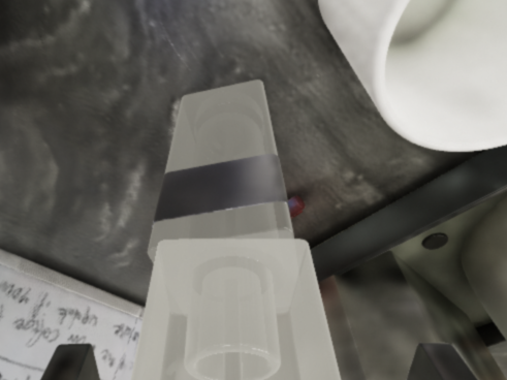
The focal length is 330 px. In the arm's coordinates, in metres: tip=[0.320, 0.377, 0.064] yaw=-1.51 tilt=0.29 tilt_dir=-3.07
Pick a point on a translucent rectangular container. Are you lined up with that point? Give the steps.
Translucent rectangular container: at (239, 158)
Where the gripper would land: (244, 255)
Gap right in the image ≈ 0.000 m
Gap up in the image ≈ 0.010 m
Image right, in the arm's axes = (cos(yaw), sin(yaw)) = (cos(-1.51), sin(-1.51)) = (0.061, -0.998)
Image up, in the arm's axes = (-sin(yaw), cos(yaw)) = (0.998, 0.061)
Move = gap right × image right + gap up × image up = 0.000 × (0.061, -0.998) + 0.010 × (0.998, 0.061) = (0.010, 0.001) m
Target = tip + move = (0.320, 0.377) + (0.010, 0.001) = (0.330, 0.378) m
Distance to move = √(0.010² + 0.001²) = 0.010 m
Lined up (within 0.02 m)? 0.010 < 0.02, so yes
